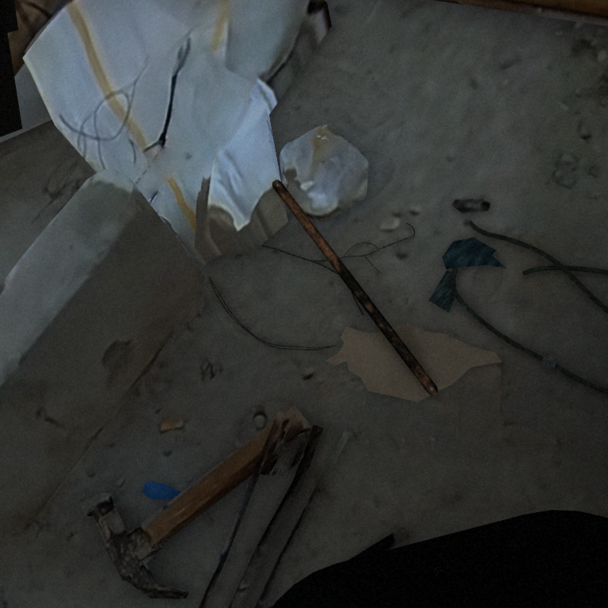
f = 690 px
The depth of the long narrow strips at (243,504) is 681 mm.
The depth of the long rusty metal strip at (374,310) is 758 mm.
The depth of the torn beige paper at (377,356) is 756 mm.
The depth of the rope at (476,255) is 772 mm.
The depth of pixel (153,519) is 708 mm.
